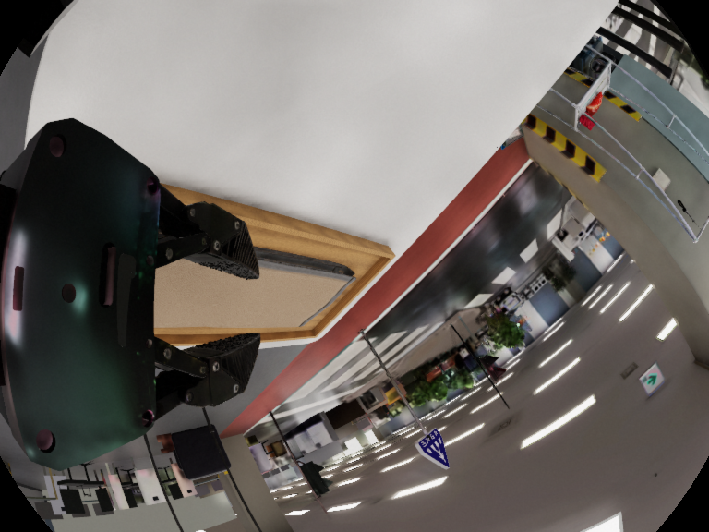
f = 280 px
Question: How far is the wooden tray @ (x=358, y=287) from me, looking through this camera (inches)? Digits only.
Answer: 20.7

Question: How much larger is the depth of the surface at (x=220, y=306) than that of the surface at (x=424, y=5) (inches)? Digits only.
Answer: 6.3

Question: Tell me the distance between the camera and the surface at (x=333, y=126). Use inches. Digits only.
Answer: 10.3

